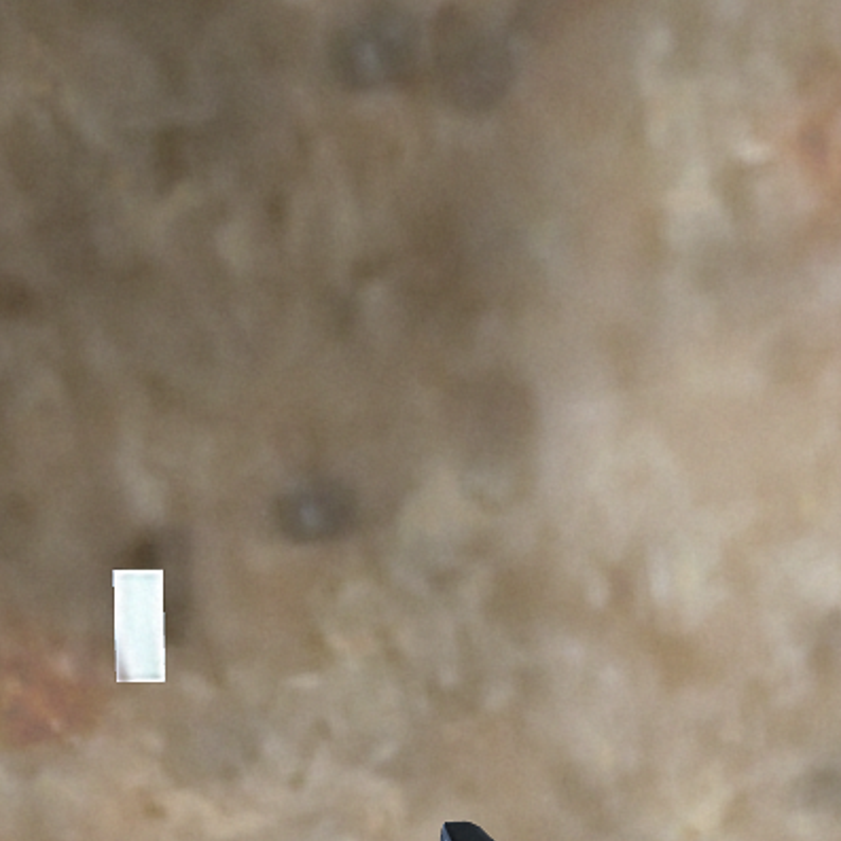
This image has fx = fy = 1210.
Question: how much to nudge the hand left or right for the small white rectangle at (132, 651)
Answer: That's 1.4 centimetres to the left.

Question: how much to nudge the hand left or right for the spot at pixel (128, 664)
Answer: That's 1.4 centimetres to the left.

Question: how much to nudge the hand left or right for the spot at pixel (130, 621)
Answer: That's 1.4 centimetres to the left.

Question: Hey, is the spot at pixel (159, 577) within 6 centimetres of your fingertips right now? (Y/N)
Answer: Y

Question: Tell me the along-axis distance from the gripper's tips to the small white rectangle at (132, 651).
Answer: 3.7 centimetres forward.

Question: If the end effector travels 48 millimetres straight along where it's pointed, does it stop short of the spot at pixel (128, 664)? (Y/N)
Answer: N

